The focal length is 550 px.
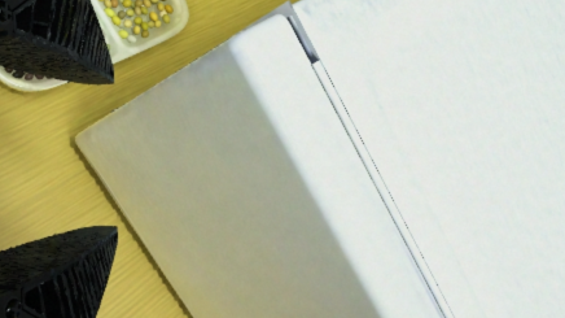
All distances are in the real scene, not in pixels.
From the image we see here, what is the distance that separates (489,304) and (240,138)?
0.16 m

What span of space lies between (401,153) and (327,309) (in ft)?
0.29

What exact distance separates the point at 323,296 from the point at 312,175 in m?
0.08

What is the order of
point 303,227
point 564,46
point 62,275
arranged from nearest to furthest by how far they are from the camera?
point 62,275 → point 303,227 → point 564,46

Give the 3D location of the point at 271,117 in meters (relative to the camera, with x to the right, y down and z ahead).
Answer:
(-0.004, -0.017, 0.224)

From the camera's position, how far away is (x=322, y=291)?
27.0 cm

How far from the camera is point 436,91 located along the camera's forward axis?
0.905 feet

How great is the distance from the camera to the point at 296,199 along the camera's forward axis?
0.795ft

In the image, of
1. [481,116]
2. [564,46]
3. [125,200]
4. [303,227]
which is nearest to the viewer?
[303,227]

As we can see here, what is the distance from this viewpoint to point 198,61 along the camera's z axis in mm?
242

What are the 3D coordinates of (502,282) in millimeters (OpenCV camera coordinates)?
(119, 67, 286)

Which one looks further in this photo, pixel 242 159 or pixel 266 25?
pixel 242 159

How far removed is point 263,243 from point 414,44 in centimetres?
12.7

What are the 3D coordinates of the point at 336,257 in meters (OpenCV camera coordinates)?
(0.024, 0.044, 0.244)

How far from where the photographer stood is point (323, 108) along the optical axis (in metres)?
0.23

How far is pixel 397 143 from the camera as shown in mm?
256

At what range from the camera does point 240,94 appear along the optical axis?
230 mm

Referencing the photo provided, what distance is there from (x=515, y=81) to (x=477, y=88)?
0.129 ft

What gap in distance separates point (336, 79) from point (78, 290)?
5.39 inches

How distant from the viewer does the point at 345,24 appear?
24.8cm

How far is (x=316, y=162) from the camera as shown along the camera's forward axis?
22.9 cm

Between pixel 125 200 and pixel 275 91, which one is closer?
pixel 275 91

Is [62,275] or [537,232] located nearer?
[62,275]
